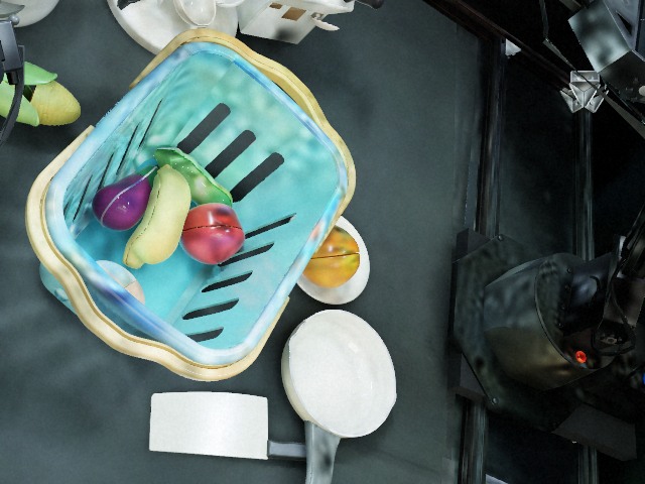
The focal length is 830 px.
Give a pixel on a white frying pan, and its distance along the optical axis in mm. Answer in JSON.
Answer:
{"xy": [328, 389], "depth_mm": 766}

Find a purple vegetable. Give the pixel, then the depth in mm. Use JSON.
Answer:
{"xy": [119, 214], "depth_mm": 666}

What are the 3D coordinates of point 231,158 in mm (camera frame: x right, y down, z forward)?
(-88, -80, 798)

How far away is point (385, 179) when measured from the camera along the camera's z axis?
0.911 meters

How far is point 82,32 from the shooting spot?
751 millimetres

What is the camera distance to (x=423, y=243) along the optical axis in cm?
91.1

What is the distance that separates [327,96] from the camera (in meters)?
0.905

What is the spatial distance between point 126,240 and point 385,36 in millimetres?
457

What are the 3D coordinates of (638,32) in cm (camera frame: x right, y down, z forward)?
(21.4, -14.1, 56.0)

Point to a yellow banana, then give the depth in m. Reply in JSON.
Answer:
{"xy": [170, 214], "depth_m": 0.674}

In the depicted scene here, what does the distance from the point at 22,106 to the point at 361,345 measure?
371 millimetres

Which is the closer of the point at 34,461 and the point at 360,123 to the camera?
the point at 34,461

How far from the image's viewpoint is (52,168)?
54.8 centimetres

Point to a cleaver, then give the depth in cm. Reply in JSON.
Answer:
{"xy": [233, 429], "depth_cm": 69.2}

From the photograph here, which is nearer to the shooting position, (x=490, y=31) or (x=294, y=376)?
(x=294, y=376)

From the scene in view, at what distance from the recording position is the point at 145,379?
0.669m

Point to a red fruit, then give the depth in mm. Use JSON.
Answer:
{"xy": [214, 240], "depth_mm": 691}

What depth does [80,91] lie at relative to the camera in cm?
72.8

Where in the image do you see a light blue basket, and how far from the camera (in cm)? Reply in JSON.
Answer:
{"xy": [282, 123], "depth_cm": 69.5}

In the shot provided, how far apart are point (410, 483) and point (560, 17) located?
0.650 meters

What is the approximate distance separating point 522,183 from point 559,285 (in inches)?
9.86

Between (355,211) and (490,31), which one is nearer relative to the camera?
(355,211)

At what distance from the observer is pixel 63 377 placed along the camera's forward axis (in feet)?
2.072
